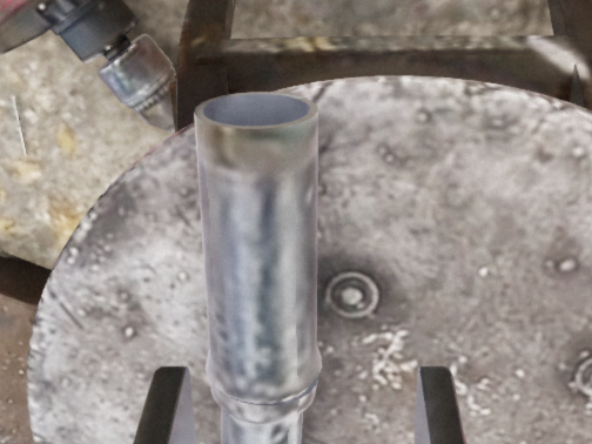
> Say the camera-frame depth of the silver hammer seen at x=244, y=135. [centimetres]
19 cm
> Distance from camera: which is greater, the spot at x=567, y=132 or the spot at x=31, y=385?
the spot at x=31, y=385
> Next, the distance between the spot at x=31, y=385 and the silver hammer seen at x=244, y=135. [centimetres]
12 cm
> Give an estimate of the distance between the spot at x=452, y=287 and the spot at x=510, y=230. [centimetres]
2 cm
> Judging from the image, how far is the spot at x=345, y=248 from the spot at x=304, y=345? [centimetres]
3 cm
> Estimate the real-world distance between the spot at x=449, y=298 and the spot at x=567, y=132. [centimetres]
6 cm
